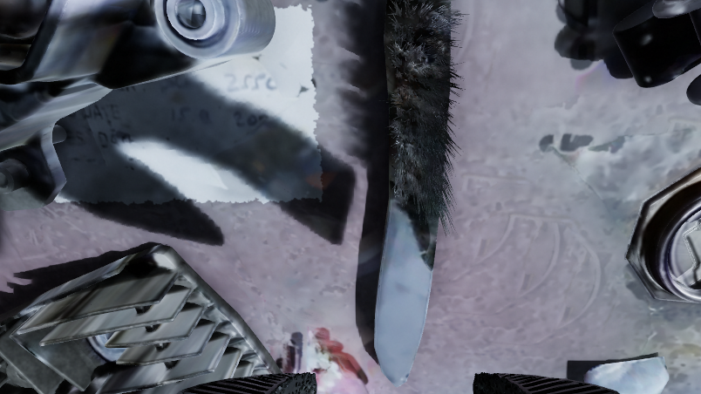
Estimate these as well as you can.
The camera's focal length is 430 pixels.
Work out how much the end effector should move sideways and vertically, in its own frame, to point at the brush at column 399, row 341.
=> Move 4 millimetres to the right and 14 millimetres down.
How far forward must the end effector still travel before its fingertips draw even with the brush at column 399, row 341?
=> The brush at column 399, row 341: 59 millimetres.
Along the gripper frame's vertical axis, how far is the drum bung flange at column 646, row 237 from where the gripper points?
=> The up/down offset of the drum bung flange at column 646, row 237 from the tool axis, in gripper coordinates, is 41 millimetres up.
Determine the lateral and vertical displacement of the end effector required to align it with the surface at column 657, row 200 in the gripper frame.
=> Aligning the claw with the surface at column 657, row 200 in the tool frame takes 132 millimetres to the right and 61 millimetres up.
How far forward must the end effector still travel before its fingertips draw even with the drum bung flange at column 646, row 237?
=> The drum bung flange at column 646, row 237: 54 millimetres.
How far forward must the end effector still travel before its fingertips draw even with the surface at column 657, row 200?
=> The surface at column 657, row 200: 48 millimetres.
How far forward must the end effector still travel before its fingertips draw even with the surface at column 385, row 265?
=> The surface at column 385, row 265: 43 millimetres.
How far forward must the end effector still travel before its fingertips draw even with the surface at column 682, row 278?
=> The surface at column 682, row 278: 62 millimetres.
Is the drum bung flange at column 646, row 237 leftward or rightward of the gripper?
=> That's right.
